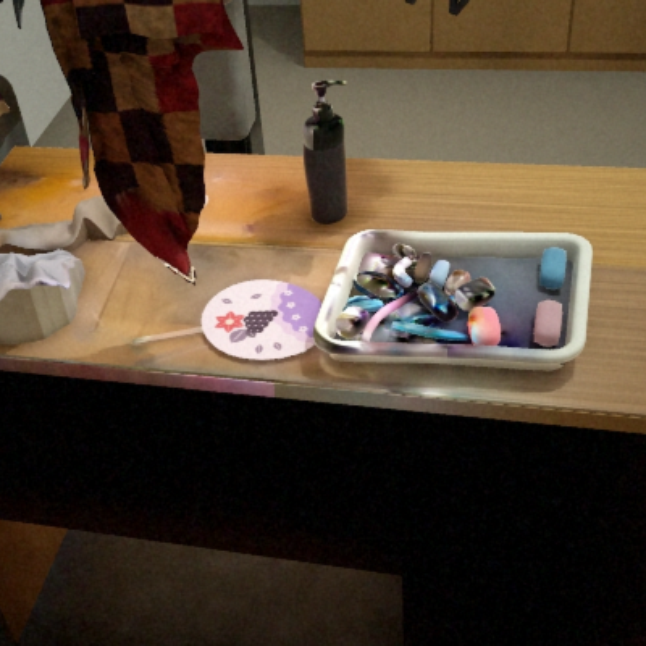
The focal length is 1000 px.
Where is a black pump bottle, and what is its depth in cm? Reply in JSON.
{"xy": [331, 163], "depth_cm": 149.1}
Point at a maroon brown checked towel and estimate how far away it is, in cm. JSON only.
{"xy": [144, 173], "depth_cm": 124.4}
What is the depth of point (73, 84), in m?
1.105
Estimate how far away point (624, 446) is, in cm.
124.1
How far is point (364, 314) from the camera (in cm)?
130.6
